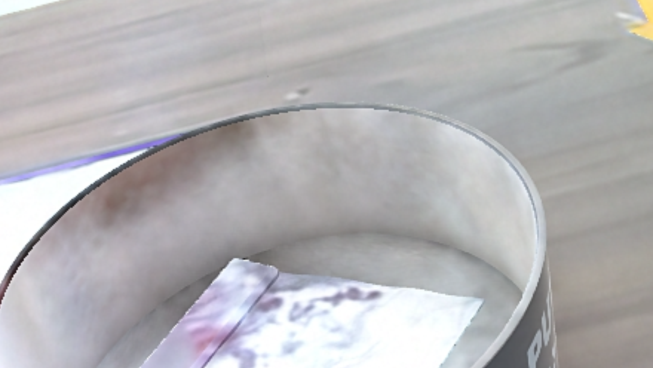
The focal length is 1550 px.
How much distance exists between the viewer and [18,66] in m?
0.775

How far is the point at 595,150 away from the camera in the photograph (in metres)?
0.608

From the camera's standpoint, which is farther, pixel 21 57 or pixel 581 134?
pixel 21 57

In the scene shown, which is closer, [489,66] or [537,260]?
[537,260]

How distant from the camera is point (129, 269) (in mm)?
554

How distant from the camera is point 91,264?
54.0 cm

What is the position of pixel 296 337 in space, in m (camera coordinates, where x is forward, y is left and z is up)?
(0.532, 0.010, -0.053)

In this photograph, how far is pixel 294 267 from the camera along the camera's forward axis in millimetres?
571

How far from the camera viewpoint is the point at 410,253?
0.559 metres

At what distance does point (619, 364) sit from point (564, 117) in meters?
0.147

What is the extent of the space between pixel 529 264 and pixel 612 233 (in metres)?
0.073

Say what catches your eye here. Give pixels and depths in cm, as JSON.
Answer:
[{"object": "putty bucket", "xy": [95, 281], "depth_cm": 54.3}]

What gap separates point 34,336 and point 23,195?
18.2 centimetres

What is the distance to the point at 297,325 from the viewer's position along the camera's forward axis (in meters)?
0.537

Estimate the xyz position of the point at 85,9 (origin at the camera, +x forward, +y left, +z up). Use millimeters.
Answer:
(805, 122, 88)

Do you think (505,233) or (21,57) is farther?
(21,57)

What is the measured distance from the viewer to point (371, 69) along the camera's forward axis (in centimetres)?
69.5

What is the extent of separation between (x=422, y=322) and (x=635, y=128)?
14.6 centimetres
